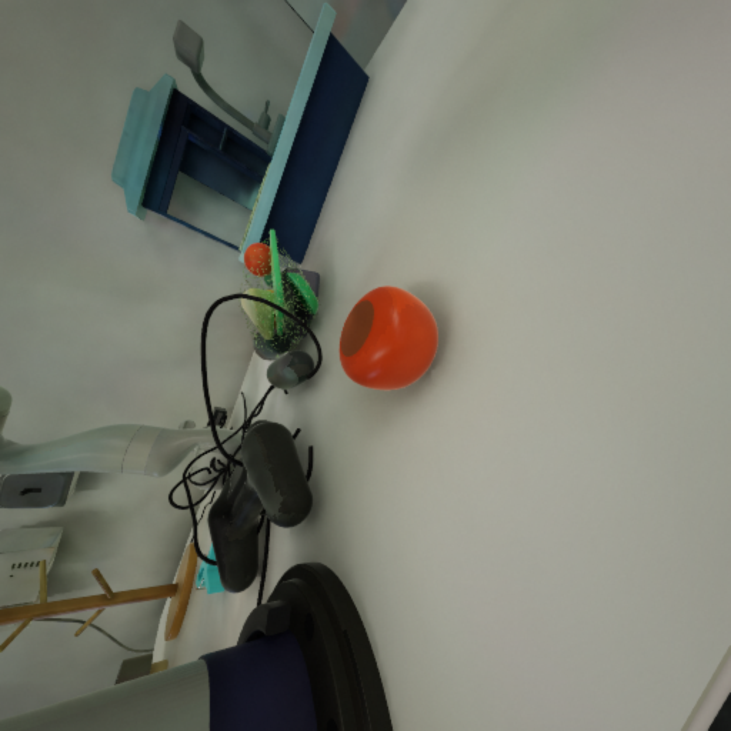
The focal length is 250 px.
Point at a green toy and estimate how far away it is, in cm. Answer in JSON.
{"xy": [300, 280], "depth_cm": 27.7}
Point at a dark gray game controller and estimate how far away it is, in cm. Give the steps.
Location: (251, 490)
Opposite edges: (223, 588), (293, 438)
Size in pixels = √((293 − 223)² + (588 − 438)²) = 166 px
Actual size ≈ 15.5 cm
Depth = focal length × actual size / size in pixels = 250 × 15.5 / 166 = 23.3 cm
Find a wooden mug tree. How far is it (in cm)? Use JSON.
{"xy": [30, 613], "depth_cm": 43.4}
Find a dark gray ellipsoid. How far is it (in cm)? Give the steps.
Location: (291, 377)
Opposite edges: (283, 355), (298, 385)
Size in pixels = √((298 − 283)² + (385 − 355)²) = 34 px
Actual size ≈ 3.5 cm
Depth = focal length × actual size / size in pixels = 250 × 3.5 / 34 = 25.7 cm
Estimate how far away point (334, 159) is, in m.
0.468
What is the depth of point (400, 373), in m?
0.122
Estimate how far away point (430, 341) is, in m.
0.123
